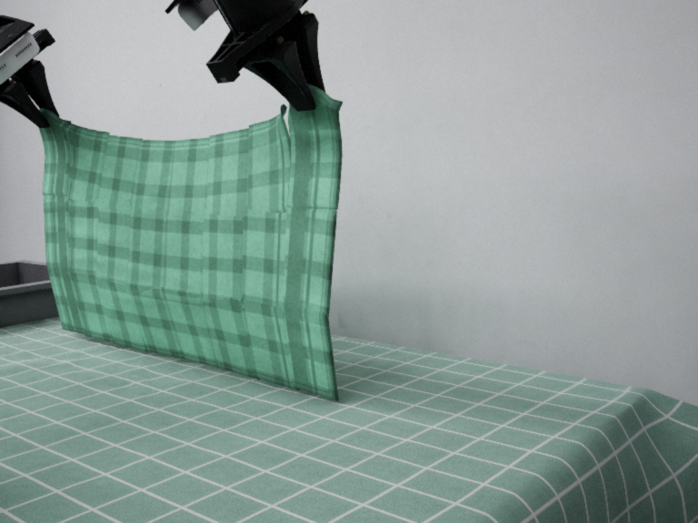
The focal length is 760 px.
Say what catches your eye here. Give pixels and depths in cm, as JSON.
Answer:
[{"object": "hand towel", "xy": [174, 217], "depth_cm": 85.3}]

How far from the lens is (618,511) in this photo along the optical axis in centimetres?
62.5

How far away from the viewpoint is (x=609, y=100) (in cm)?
75.4

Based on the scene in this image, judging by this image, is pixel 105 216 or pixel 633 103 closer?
pixel 633 103

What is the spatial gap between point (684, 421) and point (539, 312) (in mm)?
182

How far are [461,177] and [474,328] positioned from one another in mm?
174

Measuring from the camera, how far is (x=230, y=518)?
19.69 inches

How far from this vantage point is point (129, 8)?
4.004 ft

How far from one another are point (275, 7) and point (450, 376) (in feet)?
1.373

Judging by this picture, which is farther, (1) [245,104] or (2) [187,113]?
(2) [187,113]

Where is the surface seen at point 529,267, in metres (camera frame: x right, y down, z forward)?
(0.196, 0.006, 0.830)

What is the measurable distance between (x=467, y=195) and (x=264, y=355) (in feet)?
0.957

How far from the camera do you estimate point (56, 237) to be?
1004 millimetres

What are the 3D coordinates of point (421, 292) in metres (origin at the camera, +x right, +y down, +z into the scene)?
(0.087, 0.038, 0.925)

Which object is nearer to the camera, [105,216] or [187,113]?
[105,216]

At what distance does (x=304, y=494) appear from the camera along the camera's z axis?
1.754 ft

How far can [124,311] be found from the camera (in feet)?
3.067

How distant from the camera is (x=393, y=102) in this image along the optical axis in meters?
0.918
